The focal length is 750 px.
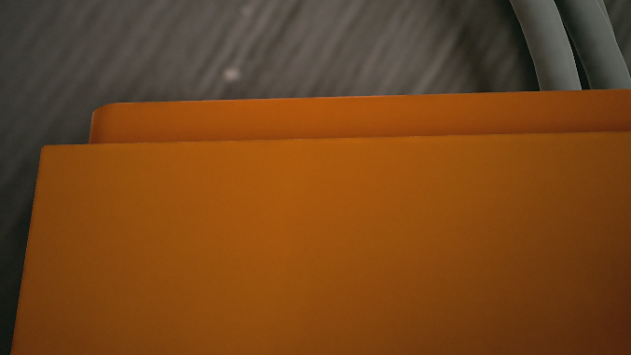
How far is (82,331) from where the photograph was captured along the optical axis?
6.7 cm

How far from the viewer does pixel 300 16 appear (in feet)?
0.382

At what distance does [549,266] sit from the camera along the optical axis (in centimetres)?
6.7

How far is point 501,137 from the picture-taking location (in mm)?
72

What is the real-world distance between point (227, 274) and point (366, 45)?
6.0 centimetres

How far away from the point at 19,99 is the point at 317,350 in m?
0.064

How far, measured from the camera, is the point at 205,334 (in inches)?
2.60

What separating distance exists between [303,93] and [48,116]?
1.46 inches

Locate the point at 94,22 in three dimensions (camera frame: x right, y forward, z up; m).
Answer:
(-0.032, 0.110, 0.023)

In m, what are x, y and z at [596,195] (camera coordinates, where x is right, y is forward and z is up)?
(0.026, 0.069, -0.002)

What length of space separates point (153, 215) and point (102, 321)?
0.035ft

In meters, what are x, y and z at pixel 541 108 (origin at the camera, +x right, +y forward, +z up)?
(0.023, 0.077, 0.007)

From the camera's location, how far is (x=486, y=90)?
12.0 cm

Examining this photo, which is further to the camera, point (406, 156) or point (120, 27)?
point (120, 27)

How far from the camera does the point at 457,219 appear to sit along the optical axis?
0.227ft

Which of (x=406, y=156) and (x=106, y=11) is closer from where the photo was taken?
(x=406, y=156)

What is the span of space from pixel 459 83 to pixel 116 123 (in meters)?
0.061

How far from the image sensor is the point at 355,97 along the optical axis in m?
0.078

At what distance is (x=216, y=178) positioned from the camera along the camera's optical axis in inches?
2.83

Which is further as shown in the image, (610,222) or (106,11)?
(106,11)

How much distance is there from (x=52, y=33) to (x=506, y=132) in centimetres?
6.8
